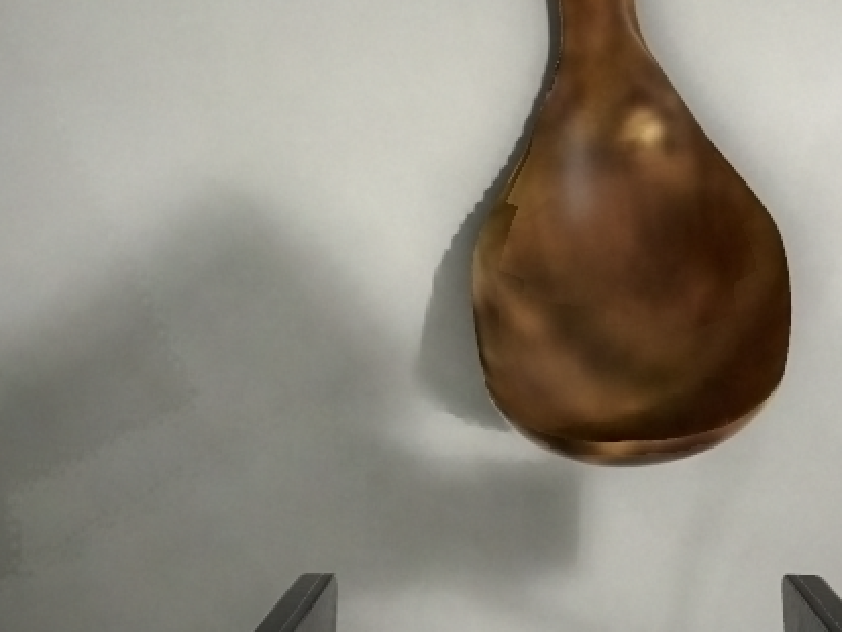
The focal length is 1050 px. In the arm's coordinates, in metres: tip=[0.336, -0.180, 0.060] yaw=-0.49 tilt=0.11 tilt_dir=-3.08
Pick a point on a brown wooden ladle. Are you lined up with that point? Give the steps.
Brown wooden ladle: pixel (610, 221)
Spot straight below the gripper: (598, 447)
Offset right in the image ≈ 0.003 m
Offset up in the image ≈ 0.062 m
Image right, in the arm's axes = (cos(yaw), sin(yaw)) = (cos(-0.49), sin(-0.49)) = (0.882, -0.471)
Image up, in the arm's axes = (-sin(yaw), cos(yaw)) = (0.471, 0.882)
Move = offset right × image right + offset up × image up = 0.003 × (0.882, -0.471) + 0.062 × (0.471, 0.882) = (0.032, 0.053) m
Target = tip + move = (0.336, -0.180) + (0.032, 0.053) = (0.368, -0.127) m
Distance to move = √(0.032² + 0.053²) = 0.062 m
Lined up (within 0.02 m)? 0.062 ≥ 0.02, so no
